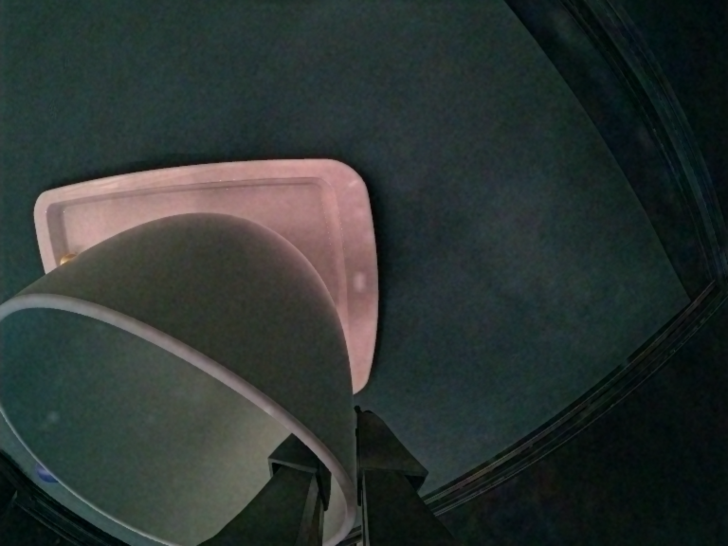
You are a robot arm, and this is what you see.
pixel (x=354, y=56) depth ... 6.1 inches
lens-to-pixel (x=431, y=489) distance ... 11.8 inches
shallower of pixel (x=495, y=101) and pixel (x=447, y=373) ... Pixel (x=495, y=101)
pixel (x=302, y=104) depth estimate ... 6.5 inches
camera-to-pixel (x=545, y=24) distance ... 5.7 inches
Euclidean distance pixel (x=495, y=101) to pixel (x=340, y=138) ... 3.1 inches
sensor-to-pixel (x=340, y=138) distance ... 6.8 inches
